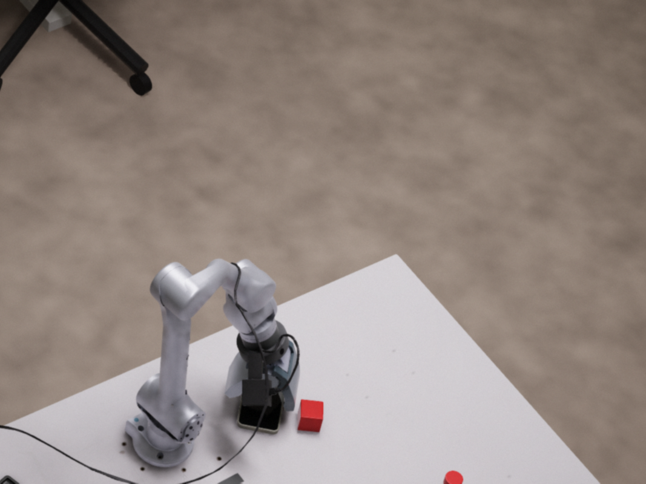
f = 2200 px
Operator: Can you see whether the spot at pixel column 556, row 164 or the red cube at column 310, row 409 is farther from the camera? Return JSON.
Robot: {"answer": "spot at pixel column 556, row 164"}
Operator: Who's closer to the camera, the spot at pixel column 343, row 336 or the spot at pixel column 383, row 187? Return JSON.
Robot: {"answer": "spot at pixel column 343, row 336"}
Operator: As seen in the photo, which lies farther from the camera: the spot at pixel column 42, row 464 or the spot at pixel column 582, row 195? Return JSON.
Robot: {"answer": "spot at pixel column 582, row 195"}
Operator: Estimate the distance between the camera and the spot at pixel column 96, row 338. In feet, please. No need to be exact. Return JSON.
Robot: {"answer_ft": 16}
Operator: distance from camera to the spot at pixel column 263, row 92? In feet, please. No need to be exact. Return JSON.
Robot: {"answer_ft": 18}
